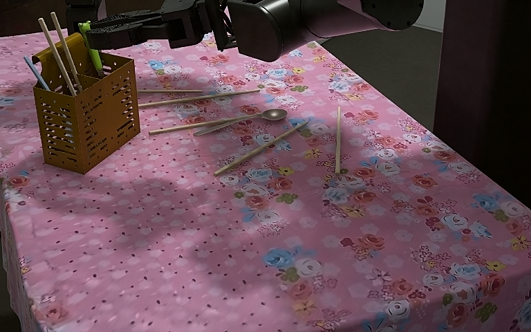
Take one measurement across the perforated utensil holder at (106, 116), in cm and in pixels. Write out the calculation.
Actual size ~ 21.2 cm
Opposite edges: (79, 33), (92, 168)
Size in pixels = sqrt((92 - 79)**2 + (168 - 33)**2) = 136 px
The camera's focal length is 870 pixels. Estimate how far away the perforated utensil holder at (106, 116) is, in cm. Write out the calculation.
Depth = focal length * actual size / size in pixels = 870 * 21.2 / 136 = 135.6 cm
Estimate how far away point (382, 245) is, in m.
1.149
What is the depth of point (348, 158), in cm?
134.8
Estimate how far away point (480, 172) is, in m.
1.306
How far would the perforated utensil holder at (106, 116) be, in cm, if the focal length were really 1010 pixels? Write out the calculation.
Depth = focal length * actual size / size in pixels = 1010 * 21.2 / 136 = 157.4 cm
